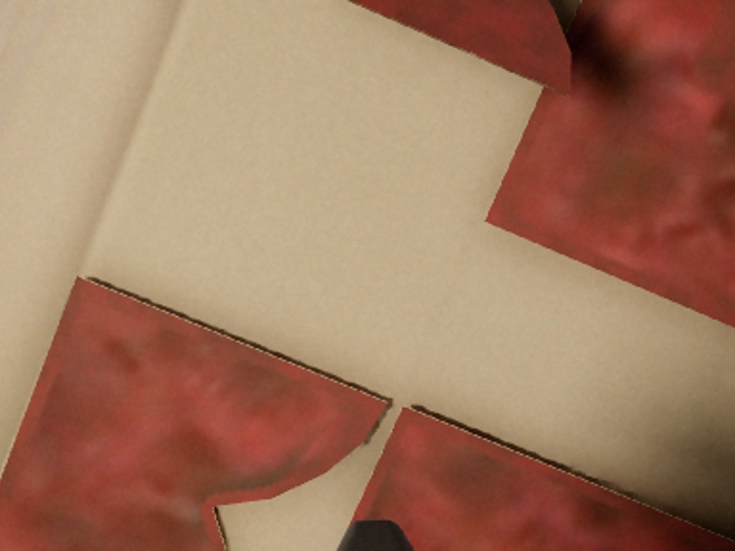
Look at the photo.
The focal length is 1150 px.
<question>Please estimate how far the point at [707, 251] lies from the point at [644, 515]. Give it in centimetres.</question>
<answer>approximately 5.5 centimetres</answer>
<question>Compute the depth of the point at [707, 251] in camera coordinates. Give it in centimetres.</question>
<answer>approximately 22.5 centimetres</answer>
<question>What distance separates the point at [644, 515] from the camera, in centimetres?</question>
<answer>approximately 23.3 centimetres</answer>
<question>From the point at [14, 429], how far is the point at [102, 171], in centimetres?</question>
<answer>approximately 5.8 centimetres</answer>
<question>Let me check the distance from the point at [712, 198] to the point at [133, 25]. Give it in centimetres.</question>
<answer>approximately 11.8 centimetres</answer>
